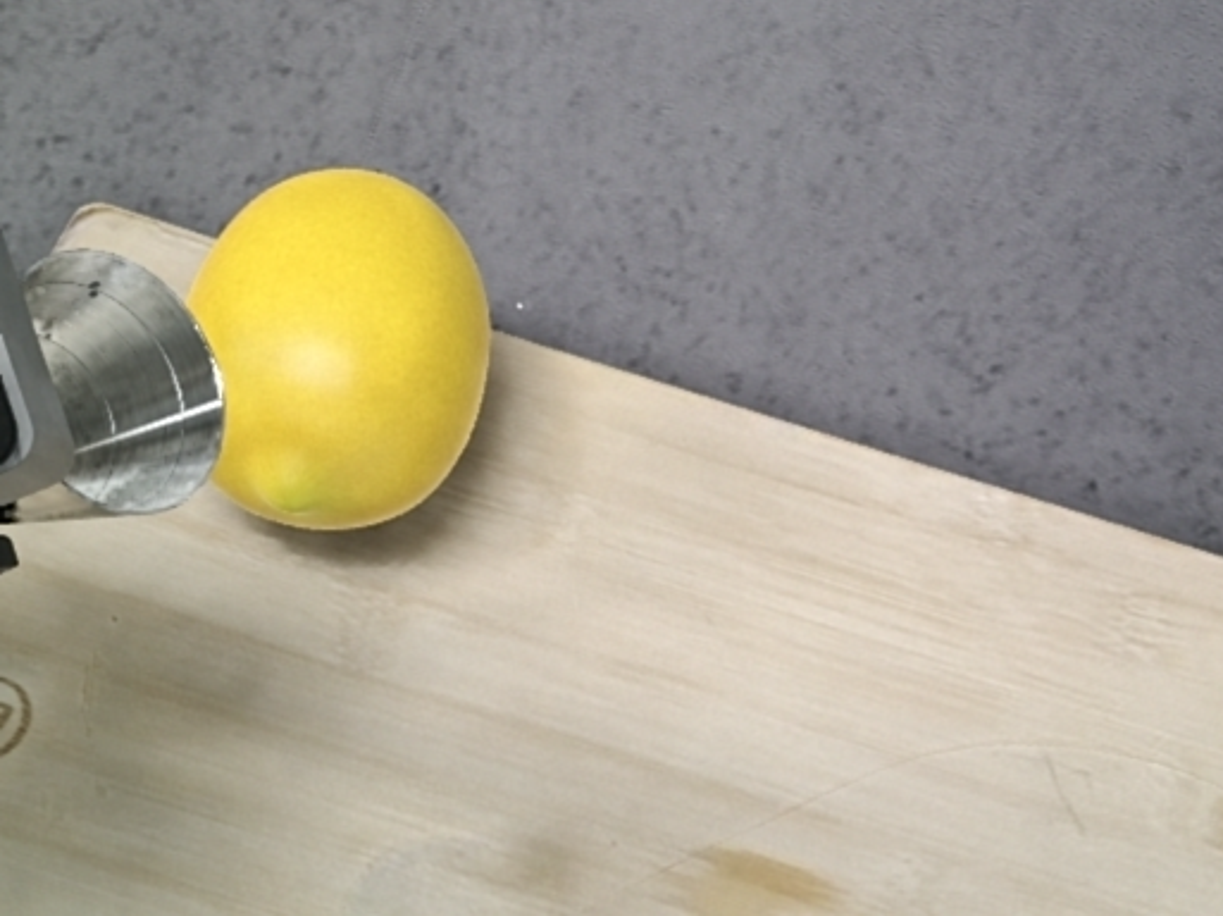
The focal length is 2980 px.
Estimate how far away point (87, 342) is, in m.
0.521
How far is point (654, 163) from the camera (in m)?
0.755
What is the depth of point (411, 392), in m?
0.603
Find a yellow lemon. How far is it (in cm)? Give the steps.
Location: (313, 337)
Edge pixels: (318, 172), (367, 524)
Span in the image = √((367 − 318)² + (524 − 172)²) = 355 px
Actual span ≈ 7.6 cm
Depth = focal length × actual span / span in the image = 2980 × 7.6 / 355 = 63.8 cm
